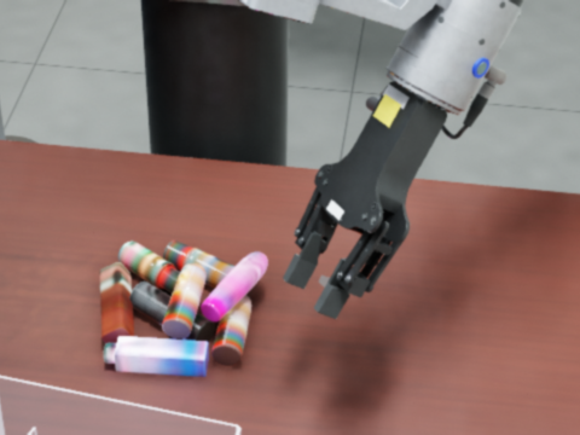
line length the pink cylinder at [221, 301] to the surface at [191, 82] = 25 centimeters
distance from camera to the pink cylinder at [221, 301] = 103 centimeters
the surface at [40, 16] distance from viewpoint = 274 centimeters
